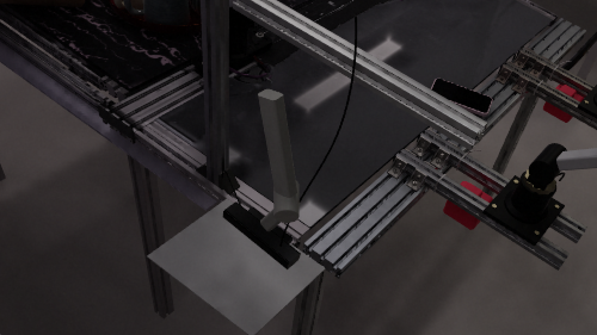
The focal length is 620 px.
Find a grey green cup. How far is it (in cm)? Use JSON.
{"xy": [166, 4], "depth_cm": 139.0}
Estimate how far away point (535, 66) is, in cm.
167.3
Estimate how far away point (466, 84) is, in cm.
156.0
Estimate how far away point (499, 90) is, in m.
1.59
